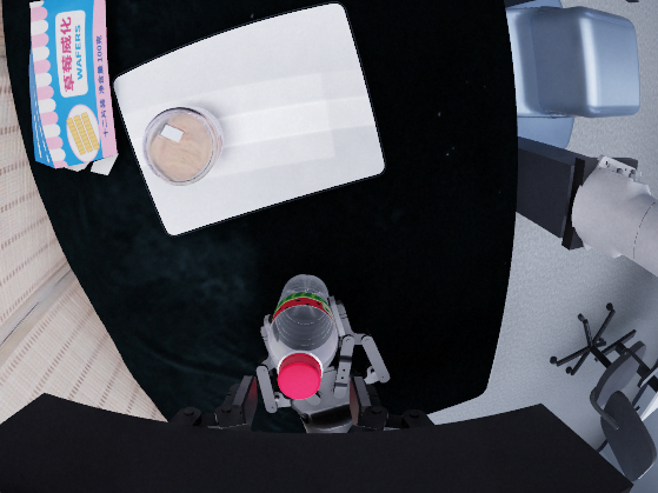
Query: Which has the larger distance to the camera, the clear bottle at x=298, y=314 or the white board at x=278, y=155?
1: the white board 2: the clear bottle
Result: 1
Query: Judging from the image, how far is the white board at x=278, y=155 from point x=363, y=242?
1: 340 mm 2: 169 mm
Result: 2
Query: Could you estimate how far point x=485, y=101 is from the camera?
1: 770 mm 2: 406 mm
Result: 2
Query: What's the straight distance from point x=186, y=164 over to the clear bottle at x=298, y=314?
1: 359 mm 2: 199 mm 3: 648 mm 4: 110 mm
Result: 2
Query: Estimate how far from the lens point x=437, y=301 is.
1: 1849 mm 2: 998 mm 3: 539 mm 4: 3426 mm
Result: 3
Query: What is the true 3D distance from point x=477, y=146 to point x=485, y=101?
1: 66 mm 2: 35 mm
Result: 1
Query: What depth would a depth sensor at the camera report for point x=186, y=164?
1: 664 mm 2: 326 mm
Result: 2
